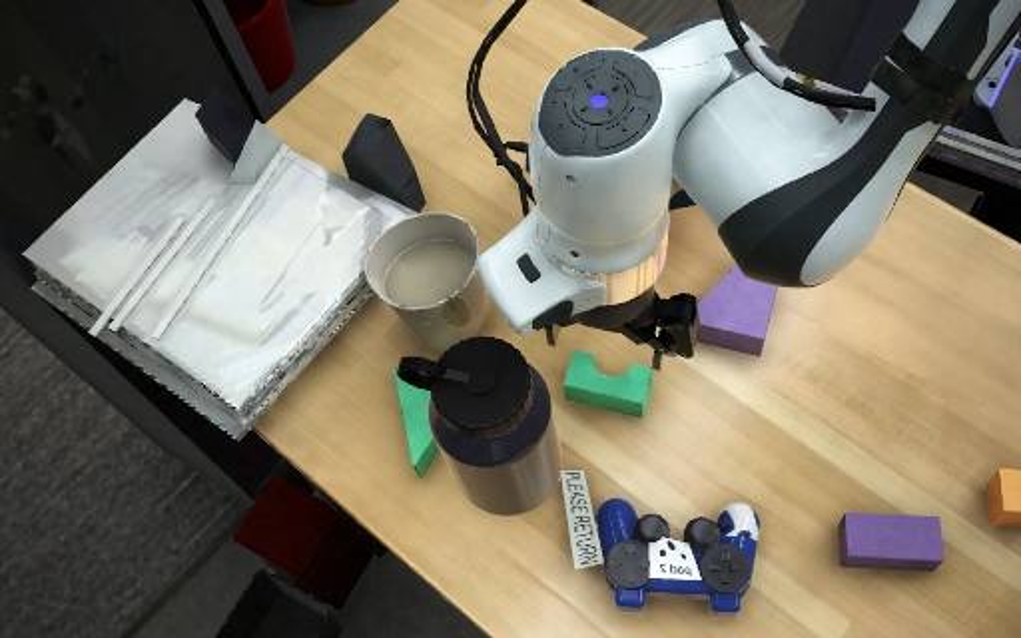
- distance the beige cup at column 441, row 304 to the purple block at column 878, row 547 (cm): 41.2
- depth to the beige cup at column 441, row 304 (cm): 91.7
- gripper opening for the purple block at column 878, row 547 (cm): 4.6
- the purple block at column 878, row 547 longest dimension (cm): 7.9
